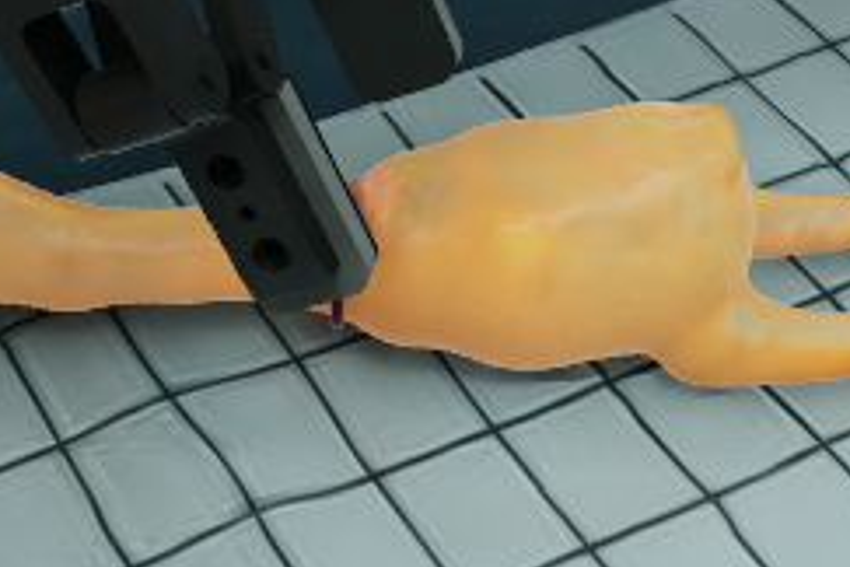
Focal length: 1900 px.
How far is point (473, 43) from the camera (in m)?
0.632
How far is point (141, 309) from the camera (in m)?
0.545
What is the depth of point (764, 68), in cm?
62.1
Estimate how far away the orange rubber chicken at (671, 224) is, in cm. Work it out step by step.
Real size: about 7.1 cm
Opposite edges: (661, 366), (681, 105)
Size in pixels = sqrt((681 - 661)^2 + (366 - 105)^2) = 262 px
Depth = focal length * real size / size in pixels = 1900 * 7.1 / 262 = 51.5 cm
